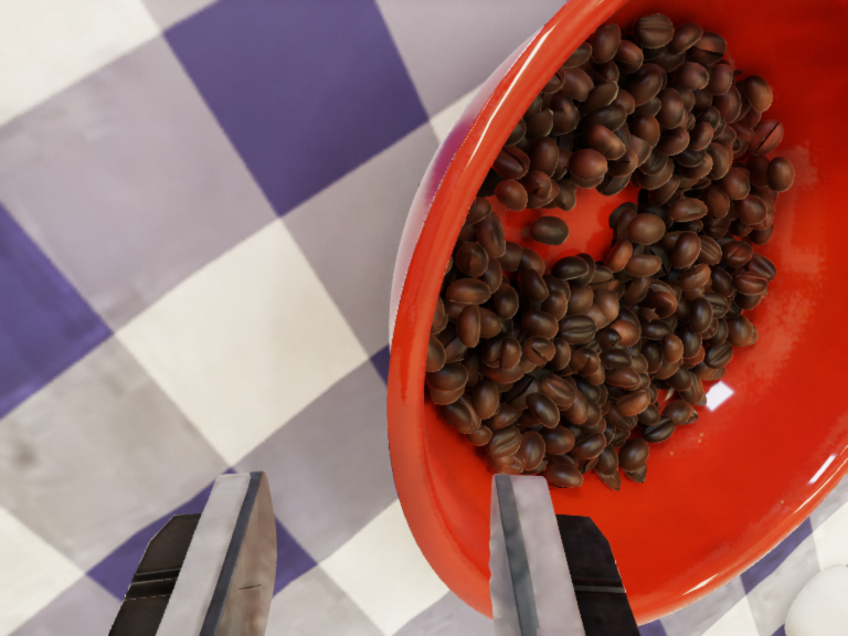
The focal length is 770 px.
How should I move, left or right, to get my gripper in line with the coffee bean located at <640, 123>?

right

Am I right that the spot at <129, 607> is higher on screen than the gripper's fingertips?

no

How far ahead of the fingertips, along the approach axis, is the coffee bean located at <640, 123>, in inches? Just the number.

3.5

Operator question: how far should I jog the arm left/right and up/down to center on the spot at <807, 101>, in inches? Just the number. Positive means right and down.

(4.1, -1.6)

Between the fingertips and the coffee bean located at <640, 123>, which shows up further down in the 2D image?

the fingertips

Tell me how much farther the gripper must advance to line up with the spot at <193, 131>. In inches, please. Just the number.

2.4

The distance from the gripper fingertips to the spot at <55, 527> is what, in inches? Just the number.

3.7

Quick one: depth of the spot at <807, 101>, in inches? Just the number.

7.8

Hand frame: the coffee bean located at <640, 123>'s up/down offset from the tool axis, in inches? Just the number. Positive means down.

-1.5

